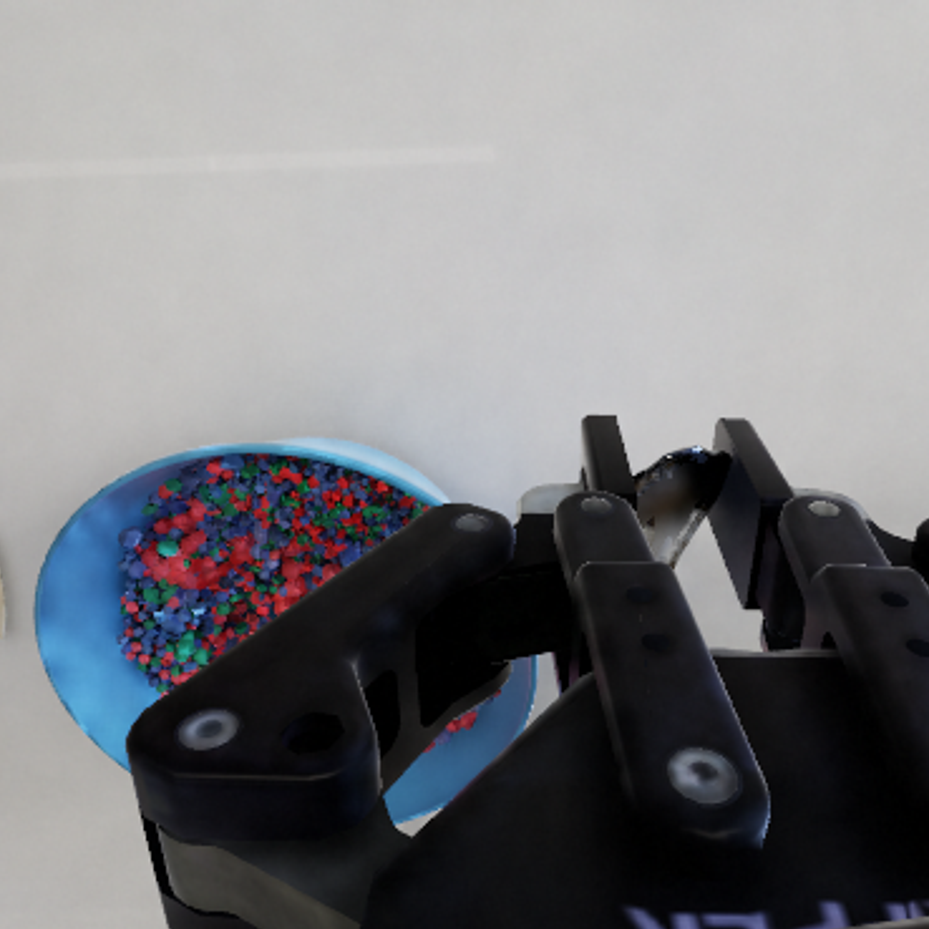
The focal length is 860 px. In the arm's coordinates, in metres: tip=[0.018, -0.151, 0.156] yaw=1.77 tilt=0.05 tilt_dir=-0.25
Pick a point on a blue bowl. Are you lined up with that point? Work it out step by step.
Blue bowl: at (86, 567)
Where the gripper would land: (608, 270)
Gap right in the picture ≈ -0.182 m
Gap up in the picture ≈ -0.098 m
Picture right, in the arm's axes = (cos(yaw), sin(yaw)) = (cos(1.77), sin(1.77)) = (-0.198, 0.980)
Picture up, in the arm's axes = (-sin(yaw), cos(yaw)) = (-0.980, -0.198)
Move = gap right * picture right + gap up * picture up = -0.182 * (-0.198, 0.980) + (-0.098) * (-0.980, -0.198) = (0.132, -0.159) m
Goal = tip + move = (0.018, -0.151) + (0.132, -0.159) = (0.150, -0.310) m
Distance to move = sqrt(0.132^2 + (-0.159)^2) = 0.207 m
Lined up (within 0.02 m)? 0.207 >= 0.02, so no
